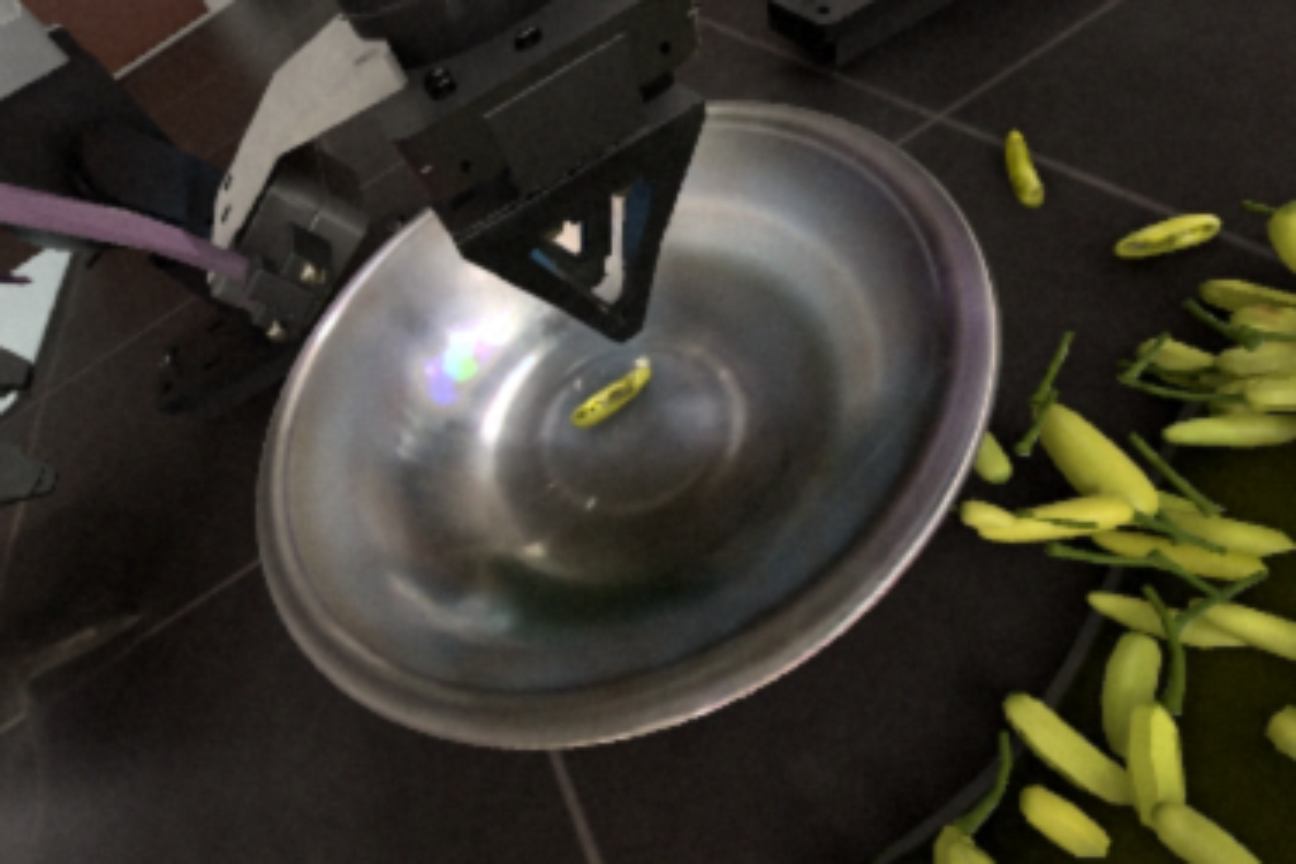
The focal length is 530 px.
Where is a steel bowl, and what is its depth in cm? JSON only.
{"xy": [423, 509], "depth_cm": 24.7}
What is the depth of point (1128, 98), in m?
0.260
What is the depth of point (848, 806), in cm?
16.5
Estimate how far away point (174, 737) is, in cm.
25.8
